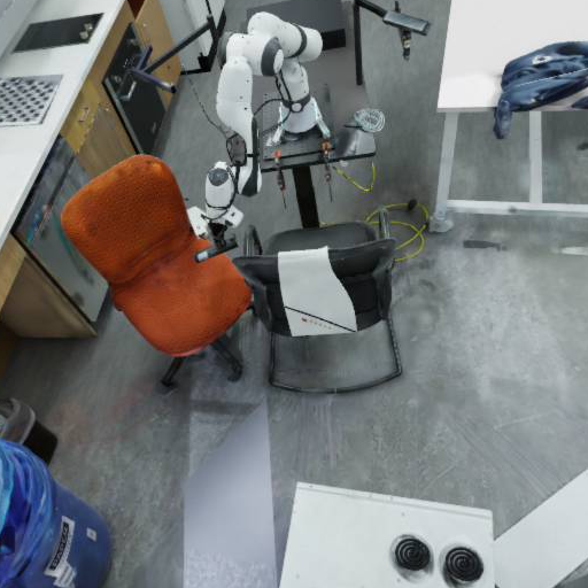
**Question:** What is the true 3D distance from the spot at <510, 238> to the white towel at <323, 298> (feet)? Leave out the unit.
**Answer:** 4.7

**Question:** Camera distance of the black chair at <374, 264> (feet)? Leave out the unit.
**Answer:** 6.3

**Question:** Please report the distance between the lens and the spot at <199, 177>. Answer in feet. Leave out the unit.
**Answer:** 11.2

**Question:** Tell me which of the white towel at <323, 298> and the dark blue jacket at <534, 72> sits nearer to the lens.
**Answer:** white towel

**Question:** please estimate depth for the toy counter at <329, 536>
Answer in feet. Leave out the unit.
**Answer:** 5.3

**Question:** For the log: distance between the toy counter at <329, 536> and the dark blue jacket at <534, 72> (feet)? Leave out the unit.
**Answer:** 6.2

